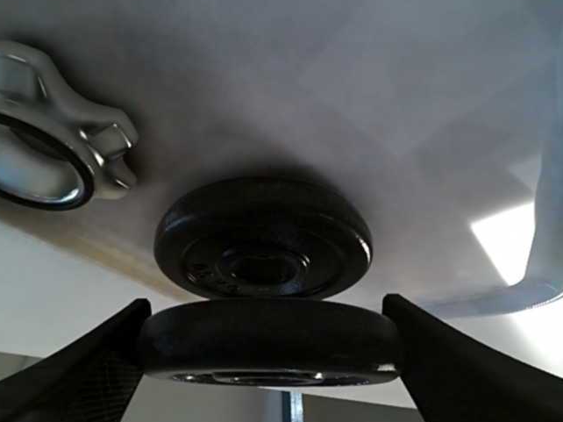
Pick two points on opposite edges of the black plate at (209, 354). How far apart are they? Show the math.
True size ~ 7.6 cm
Edges: (135, 342), (403, 342)
Apparent size = 403 - 135 = 268 px
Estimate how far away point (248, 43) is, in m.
0.064
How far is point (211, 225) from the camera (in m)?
0.094
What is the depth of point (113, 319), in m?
0.094
